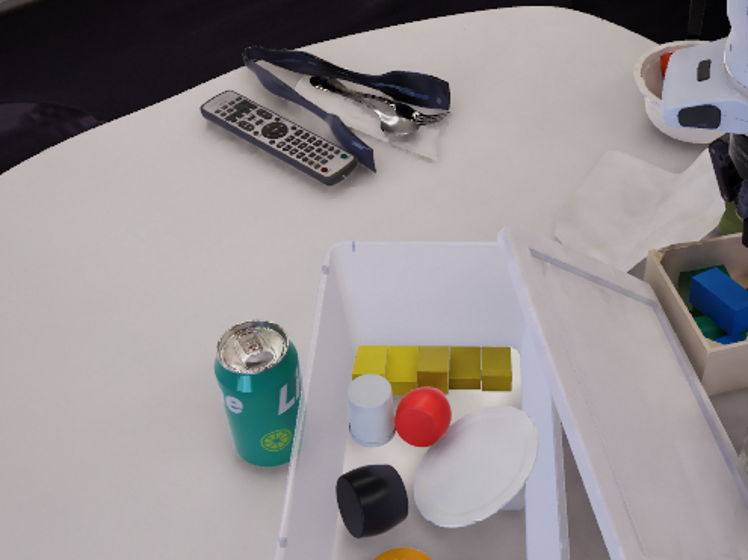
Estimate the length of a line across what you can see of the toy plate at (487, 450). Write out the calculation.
True span ≈ 11.3 cm
Edge pixels: (426, 517), (528, 415)
Span in the image = sqrt((528 - 426)^2 + (517 - 415)^2) = 144 px
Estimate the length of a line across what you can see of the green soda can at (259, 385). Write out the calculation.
True span ≈ 12.5 cm
Edge pixels: (247, 320), (276, 466)
Span in the image = sqrt((276 - 247)^2 + (466 - 320)^2) = 149 px
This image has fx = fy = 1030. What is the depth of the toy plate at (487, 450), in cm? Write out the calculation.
Depth = focal length * true span / span in the image = 1030 * 11.3 / 144 = 80.8 cm
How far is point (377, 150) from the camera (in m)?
1.162
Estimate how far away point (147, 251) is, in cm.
103.9
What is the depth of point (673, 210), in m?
1.040
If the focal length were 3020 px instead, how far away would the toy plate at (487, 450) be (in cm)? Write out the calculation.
Depth = focal length * true span / span in the image = 3020 * 11.3 / 144 = 237.0 cm
